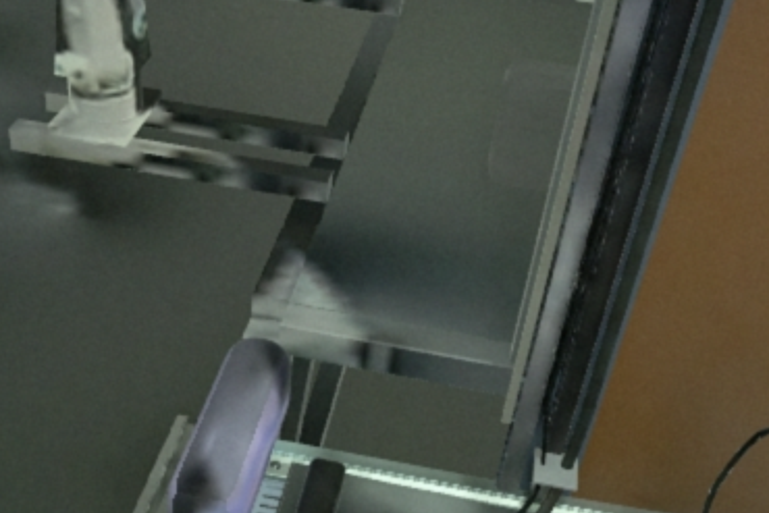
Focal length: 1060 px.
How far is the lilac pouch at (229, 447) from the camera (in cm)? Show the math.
True span: about 6.7 cm
Endpoints: (191, 434), (267, 461)
Span in the image = sqrt((267 - 191)^2 + (461 - 434)^2) = 81 px
Depth = focal length * true span / span in the image = 1060 * 6.7 / 81 = 87.7 cm
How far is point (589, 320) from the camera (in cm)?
80.4
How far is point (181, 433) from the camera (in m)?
0.958
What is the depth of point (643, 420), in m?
0.866
